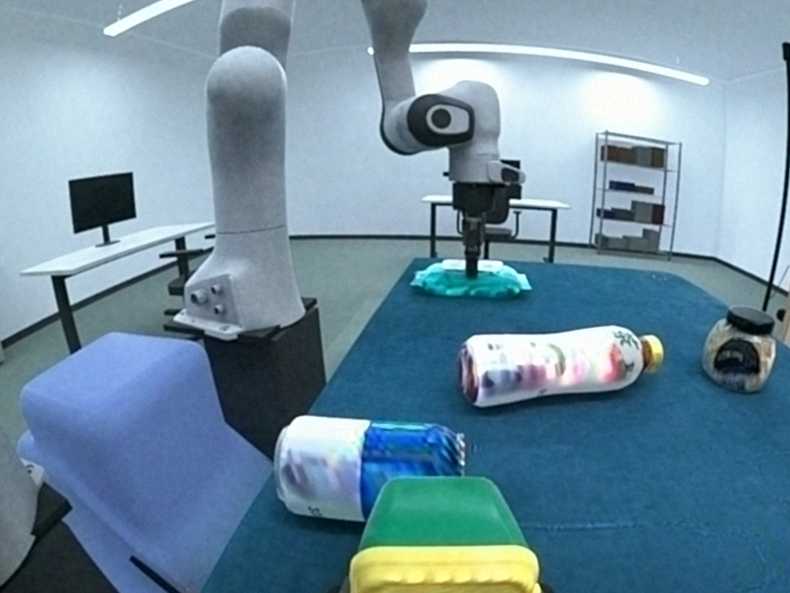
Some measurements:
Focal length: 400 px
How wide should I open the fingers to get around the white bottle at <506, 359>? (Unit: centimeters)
approximately 5.7 cm
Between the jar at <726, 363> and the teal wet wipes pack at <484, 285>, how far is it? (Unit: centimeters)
approximately 40.7 cm
